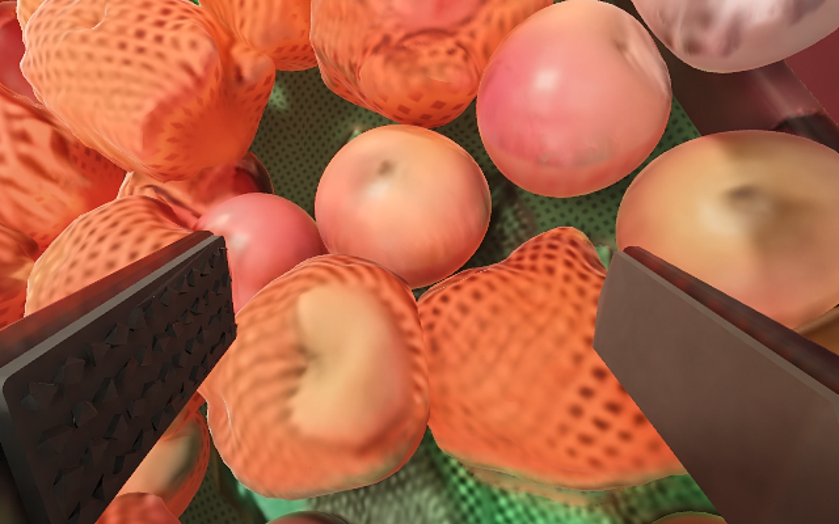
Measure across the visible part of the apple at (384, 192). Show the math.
Real size ~ 7.9 cm
Edge pixels: (326, 167), (483, 237)
Size in pixels = sqrt((483 - 326)**2 + (237 - 167)**2) = 172 px
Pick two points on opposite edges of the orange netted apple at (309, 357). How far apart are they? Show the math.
Real size ~ 8.4 cm
Edge pixels: (290, 269), (338, 492)
Size in pixels = sqrt((338 - 290)**2 + (492 - 269)**2) = 228 px
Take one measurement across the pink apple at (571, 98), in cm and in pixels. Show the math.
Real size ~ 7.4 cm
Edge pixels: (530, 15), (614, 183)
Size in pixels = sqrt((614 - 530)**2 + (183 - 15)**2) = 188 px
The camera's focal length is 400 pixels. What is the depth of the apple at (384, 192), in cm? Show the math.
Depth = focal length * real size / size in pixels = 400 * 7.9 / 172 = 18.4 cm
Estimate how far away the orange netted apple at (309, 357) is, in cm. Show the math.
Depth = focal length * real size / size in pixels = 400 * 8.4 / 228 = 14.7 cm
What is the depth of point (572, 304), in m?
0.153
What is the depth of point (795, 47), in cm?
12.7
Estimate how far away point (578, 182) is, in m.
0.162
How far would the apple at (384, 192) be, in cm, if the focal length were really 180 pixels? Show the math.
Depth = focal length * real size / size in pixels = 180 * 7.9 / 172 = 8.3 cm
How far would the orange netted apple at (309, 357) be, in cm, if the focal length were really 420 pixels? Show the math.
Depth = focal length * real size / size in pixels = 420 * 8.4 / 228 = 15.5 cm
